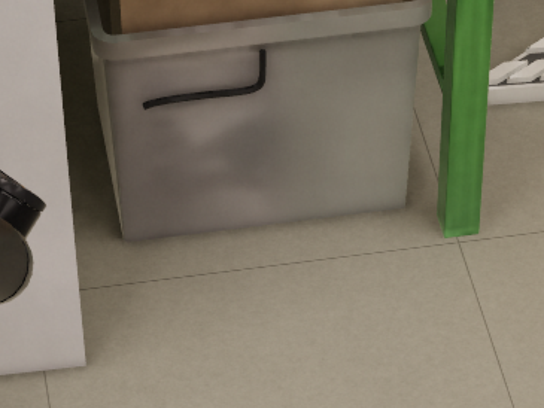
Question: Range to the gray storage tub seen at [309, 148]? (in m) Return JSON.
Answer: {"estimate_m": 3.53}

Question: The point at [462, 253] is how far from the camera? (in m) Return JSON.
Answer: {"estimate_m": 3.58}

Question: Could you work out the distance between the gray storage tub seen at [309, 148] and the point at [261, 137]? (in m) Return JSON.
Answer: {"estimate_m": 0.07}

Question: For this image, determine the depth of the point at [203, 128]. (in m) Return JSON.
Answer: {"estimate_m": 3.47}

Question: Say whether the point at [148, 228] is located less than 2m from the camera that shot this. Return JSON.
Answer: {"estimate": false}

